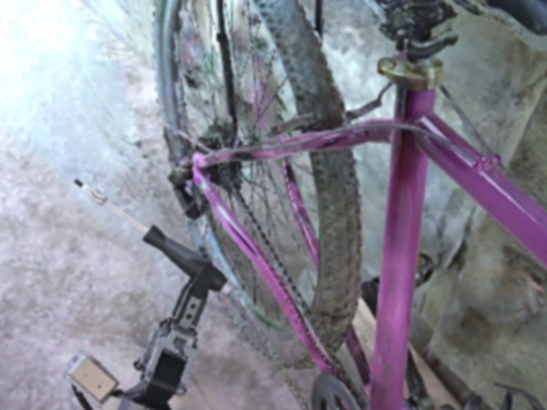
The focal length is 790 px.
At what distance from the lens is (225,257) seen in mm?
1355

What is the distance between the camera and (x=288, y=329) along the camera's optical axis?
1128 millimetres

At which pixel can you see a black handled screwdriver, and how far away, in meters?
(189,262), 0.749 meters

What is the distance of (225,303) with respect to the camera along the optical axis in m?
1.334

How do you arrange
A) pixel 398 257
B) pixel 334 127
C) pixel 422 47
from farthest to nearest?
pixel 334 127, pixel 398 257, pixel 422 47

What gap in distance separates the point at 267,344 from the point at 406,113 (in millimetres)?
500

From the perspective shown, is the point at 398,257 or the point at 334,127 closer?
the point at 398,257

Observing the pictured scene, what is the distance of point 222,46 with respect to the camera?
36.25 inches

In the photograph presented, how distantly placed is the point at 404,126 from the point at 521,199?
0.136 metres

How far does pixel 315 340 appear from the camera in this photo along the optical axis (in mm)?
988

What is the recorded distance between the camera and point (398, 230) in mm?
772

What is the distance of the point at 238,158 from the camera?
38.77 inches

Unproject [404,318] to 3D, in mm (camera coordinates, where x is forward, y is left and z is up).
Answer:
(834, -138, -119)

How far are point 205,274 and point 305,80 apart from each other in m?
0.254

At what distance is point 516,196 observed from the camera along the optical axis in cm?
61.6

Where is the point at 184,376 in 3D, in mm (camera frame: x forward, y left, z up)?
(714, 78, -152)

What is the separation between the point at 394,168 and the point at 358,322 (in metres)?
0.555
